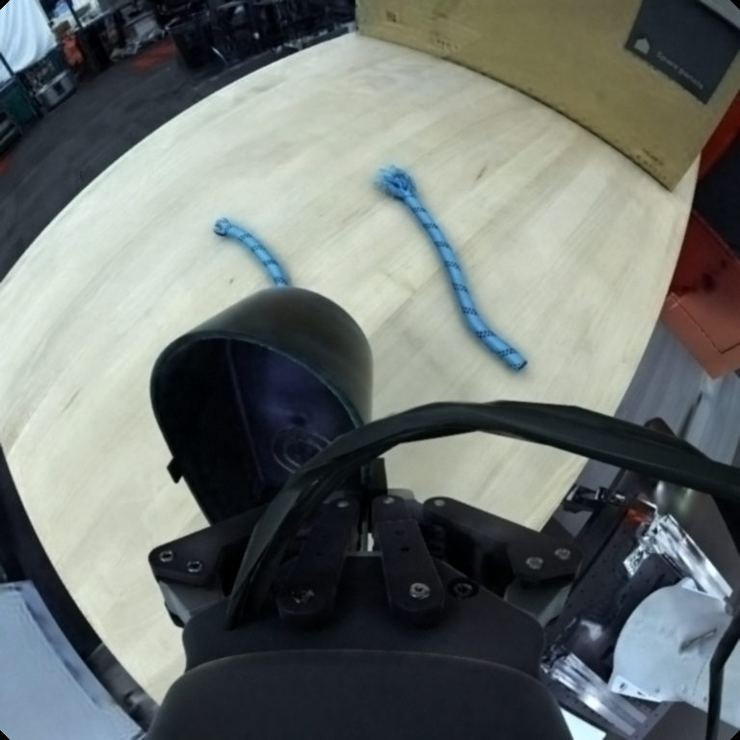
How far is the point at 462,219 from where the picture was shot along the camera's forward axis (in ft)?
1.218

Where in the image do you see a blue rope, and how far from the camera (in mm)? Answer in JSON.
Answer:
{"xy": [404, 185], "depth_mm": 365}

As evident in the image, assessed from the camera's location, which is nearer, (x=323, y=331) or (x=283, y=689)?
(x=283, y=689)

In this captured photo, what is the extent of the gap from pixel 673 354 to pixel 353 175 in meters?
1.648

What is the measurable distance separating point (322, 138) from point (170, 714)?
0.545 meters

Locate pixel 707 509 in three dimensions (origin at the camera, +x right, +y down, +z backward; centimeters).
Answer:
(57.5, 23.7, -37.7)

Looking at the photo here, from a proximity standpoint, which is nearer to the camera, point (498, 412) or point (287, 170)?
point (498, 412)

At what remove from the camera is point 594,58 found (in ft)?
1.065

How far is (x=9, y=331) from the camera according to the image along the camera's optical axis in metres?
0.346

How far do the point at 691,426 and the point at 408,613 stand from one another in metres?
1.777

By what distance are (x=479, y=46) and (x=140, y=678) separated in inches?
41.43

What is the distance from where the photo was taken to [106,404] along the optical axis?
31.0cm

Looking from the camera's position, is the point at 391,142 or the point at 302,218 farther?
the point at 391,142

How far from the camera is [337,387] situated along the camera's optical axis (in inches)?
4.42

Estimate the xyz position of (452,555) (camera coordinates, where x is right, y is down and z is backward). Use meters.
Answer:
(0.028, 0.063, -0.107)

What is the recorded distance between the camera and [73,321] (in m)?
0.344

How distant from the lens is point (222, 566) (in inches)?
3.59

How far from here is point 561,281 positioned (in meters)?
0.345
